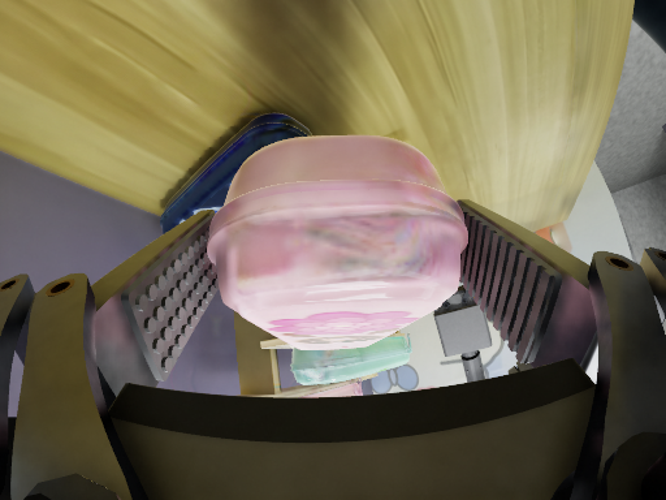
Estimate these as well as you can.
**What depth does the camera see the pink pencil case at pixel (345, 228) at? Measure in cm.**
About 6.2 centimeters from the camera.

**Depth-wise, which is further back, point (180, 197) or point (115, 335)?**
Point (180, 197).

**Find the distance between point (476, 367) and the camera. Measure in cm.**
Looks like 52.3 centimeters.

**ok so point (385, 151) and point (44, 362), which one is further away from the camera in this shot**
The farther one is point (385, 151).

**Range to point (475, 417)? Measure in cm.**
Roughly 2.2 centimeters.

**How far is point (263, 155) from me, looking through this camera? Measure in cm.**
I'd estimate 7.4 centimeters.

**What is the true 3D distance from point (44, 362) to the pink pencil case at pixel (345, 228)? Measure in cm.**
That's roughly 5.6 centimeters.

